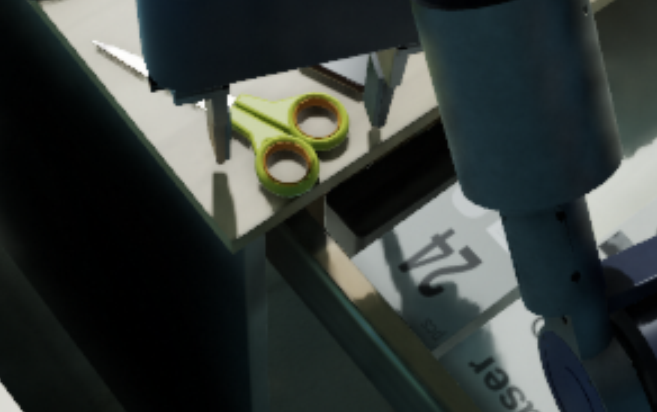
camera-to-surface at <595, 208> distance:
100.7 cm
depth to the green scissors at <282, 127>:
91.4 cm
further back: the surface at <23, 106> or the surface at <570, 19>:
the surface at <23, 106>
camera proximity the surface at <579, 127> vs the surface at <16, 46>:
the surface at <579, 127>
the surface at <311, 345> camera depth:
167.0 cm
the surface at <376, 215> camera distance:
96.0 cm
